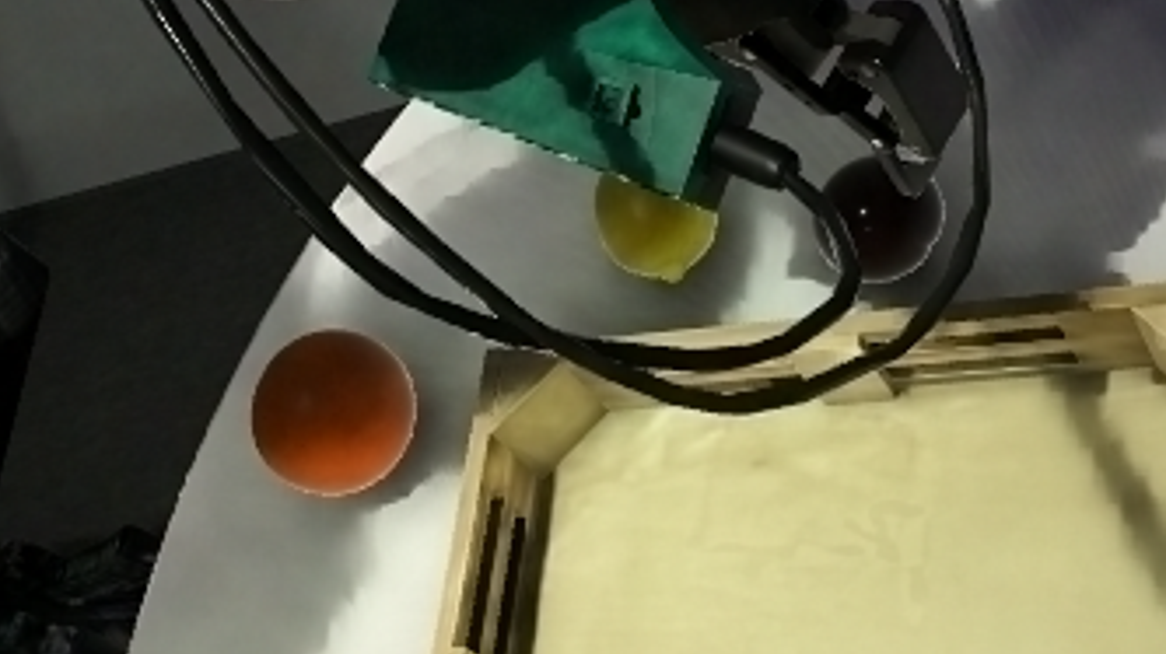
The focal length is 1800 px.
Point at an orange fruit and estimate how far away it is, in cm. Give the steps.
Location: (330, 424)
Edge pixels: (334, 329), (334, 496)
Size in pixels = 496 - 329 = 167 px
Actual size ≈ 7.0 cm
Distance = focal length × actual size / size in pixels = 1800 × 7.0 / 167 = 75.4 cm
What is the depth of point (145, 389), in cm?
195.1
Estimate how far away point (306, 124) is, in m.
0.384
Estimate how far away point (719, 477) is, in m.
0.721
